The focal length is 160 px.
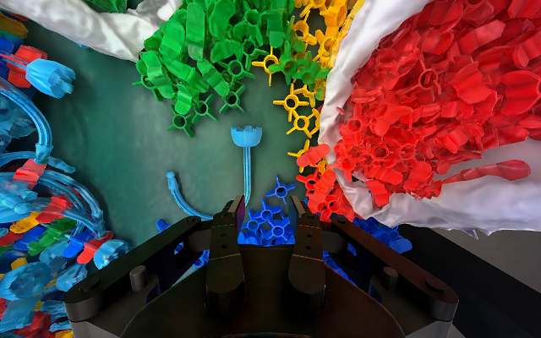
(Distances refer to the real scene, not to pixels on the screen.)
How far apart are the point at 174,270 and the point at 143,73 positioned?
26.0cm

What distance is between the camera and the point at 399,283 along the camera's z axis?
6.5cm

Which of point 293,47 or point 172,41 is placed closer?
point 172,41

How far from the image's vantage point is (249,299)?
0.054 meters

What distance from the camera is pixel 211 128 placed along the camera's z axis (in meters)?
0.274

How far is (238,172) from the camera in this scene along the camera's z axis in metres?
0.291

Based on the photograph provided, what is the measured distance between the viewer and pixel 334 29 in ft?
0.758

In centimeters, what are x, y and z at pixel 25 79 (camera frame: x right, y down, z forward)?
(-32.8, -11.9, 21.9)

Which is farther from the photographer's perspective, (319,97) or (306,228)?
(319,97)

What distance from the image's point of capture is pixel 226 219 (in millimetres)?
104

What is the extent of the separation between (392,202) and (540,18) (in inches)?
8.75

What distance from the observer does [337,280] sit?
62 millimetres

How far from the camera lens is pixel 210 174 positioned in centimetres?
29.0

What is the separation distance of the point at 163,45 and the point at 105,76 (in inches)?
5.70

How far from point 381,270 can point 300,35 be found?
303 millimetres

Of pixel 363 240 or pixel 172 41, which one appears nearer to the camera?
pixel 363 240

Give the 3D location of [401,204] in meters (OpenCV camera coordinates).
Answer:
(0.179, 0.049, 0.223)

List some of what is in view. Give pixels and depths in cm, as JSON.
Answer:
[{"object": "green connector", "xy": [231, 93], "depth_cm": 24.8}, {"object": "light blue tube", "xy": [245, 141], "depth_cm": 23.6}, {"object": "red connector", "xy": [407, 157], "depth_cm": 21.2}]
